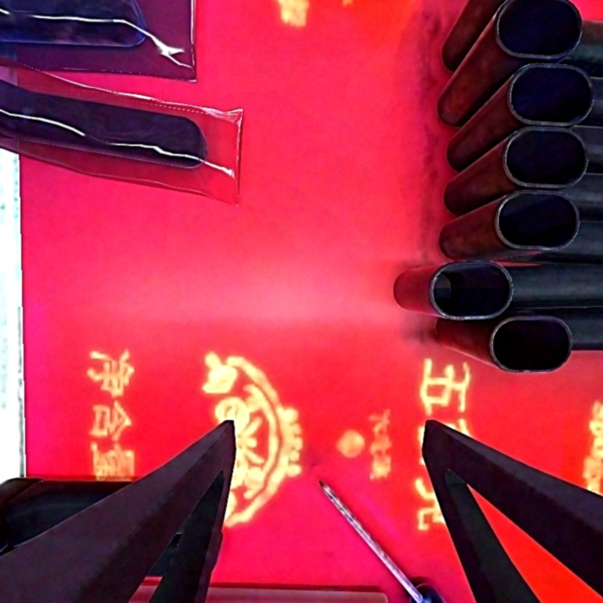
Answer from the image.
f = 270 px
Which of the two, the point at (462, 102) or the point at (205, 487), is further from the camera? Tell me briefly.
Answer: The point at (462, 102) is the farther one.
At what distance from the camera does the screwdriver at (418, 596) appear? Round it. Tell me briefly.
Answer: Depth: 6in.
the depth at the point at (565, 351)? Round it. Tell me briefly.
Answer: 4in.
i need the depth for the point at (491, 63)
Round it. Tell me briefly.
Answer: About 4in.
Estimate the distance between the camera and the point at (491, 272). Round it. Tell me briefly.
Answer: Roughly 5in.
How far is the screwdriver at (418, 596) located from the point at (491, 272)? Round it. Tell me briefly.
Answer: 7in or so.
